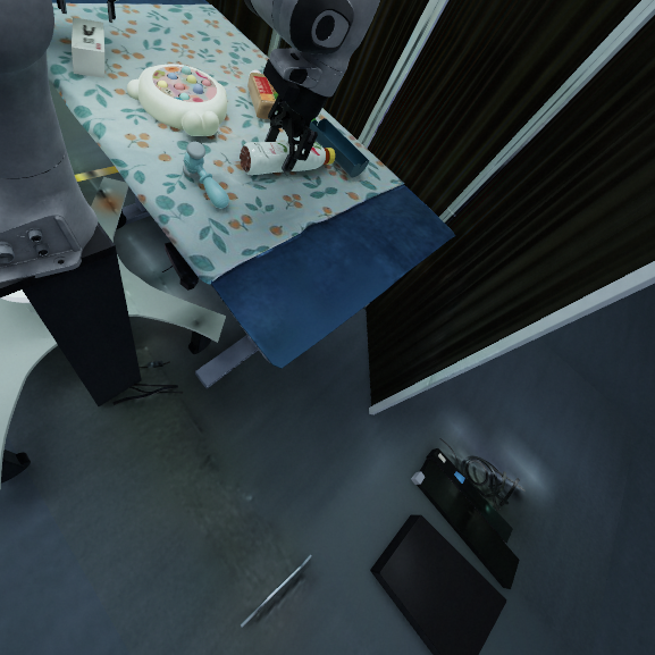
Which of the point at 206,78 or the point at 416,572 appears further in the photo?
the point at 416,572

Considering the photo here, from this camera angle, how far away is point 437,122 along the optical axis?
1079 millimetres

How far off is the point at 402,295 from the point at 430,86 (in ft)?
2.326

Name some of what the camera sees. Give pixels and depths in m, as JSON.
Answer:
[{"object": "light blue toy mallet", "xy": [195, 160], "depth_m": 0.579}]

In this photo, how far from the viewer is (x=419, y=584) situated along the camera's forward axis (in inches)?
45.04

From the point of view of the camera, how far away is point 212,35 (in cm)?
88.9

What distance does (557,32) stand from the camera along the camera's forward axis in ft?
2.525

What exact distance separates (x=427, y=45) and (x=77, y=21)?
39.50 inches

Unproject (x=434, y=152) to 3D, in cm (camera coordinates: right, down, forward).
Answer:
(34.6, -59.6, 111.6)

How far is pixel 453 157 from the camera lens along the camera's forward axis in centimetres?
106.4

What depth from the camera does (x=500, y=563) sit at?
51.43 inches

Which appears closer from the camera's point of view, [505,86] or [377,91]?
[505,86]

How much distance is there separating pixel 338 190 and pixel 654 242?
559 millimetres

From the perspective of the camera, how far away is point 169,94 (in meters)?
0.636

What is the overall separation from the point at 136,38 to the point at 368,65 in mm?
803

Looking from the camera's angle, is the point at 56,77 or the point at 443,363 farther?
the point at 443,363

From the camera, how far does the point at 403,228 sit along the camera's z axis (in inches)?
31.59

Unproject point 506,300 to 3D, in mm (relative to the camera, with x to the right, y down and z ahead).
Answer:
(417, -80, 868)
